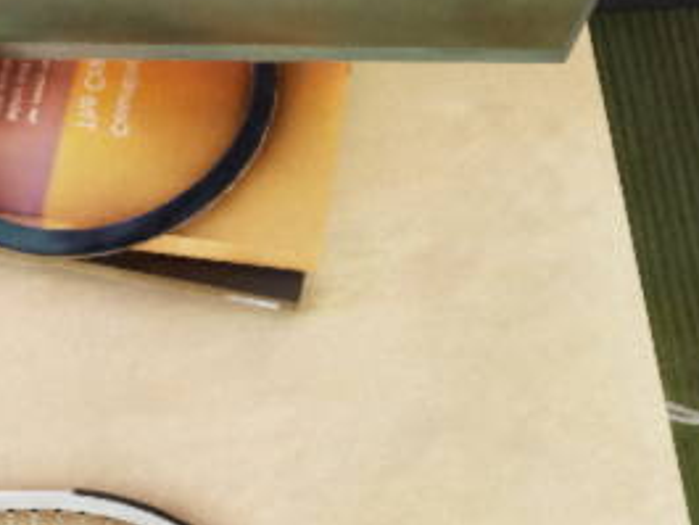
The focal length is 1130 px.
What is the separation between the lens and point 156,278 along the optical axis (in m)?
0.710

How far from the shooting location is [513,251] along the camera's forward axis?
0.759 metres

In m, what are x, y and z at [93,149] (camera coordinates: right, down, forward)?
(-0.143, -0.066, 0.676)

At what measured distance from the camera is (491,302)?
2.458 ft

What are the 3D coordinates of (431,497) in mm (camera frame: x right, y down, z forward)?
(53, 145, 716)

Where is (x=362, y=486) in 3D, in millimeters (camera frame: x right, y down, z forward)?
(11, 136, 715)

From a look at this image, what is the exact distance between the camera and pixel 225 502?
0.707m

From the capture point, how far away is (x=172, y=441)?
28.08 inches

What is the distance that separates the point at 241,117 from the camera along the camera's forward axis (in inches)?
27.08

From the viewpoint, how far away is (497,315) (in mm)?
747

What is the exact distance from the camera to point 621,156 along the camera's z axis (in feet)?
5.280

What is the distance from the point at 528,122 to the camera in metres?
0.783
